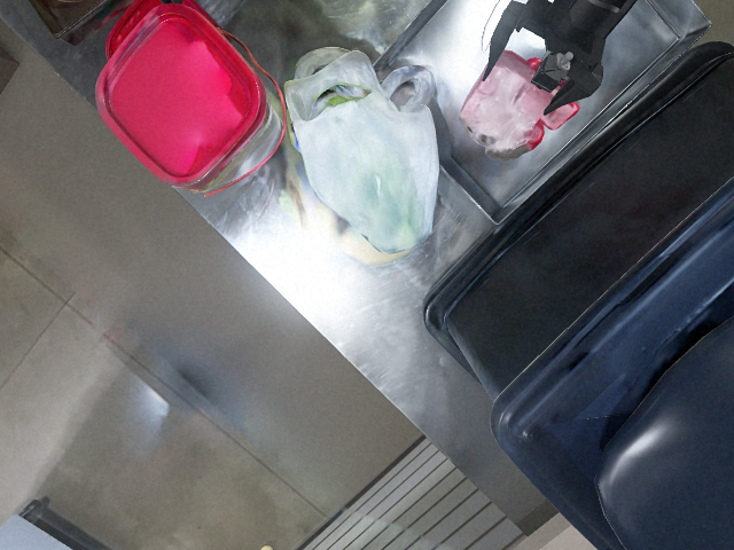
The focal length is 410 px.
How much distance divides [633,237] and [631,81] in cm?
37.9

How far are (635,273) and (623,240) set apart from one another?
0.298 ft

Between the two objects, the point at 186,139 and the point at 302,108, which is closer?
the point at 186,139

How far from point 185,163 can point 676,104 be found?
65.2 cm

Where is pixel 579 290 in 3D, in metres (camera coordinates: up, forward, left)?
(-0.016, 0.428, -0.219)

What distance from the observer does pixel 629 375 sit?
0.35 m

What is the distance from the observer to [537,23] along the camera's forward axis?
1.522ft

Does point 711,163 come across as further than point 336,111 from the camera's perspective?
No

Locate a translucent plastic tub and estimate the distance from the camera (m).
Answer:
[264,138], 0.547 m

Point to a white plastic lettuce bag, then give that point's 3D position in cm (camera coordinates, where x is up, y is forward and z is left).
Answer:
[391,193], at (12.0, 60.5, -3.6)

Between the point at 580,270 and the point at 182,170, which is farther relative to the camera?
the point at 182,170

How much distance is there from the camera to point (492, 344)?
49.1cm

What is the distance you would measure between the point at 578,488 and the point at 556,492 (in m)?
0.02

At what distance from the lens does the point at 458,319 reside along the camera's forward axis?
619 millimetres

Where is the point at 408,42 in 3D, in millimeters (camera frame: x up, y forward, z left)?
(365, 652, -66)

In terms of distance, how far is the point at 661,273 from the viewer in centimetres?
34.6

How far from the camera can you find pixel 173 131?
0.49 meters

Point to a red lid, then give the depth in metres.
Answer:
(188, 135), 0.488 metres

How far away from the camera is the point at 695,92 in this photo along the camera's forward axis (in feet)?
1.83

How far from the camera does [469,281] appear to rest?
65.8 centimetres
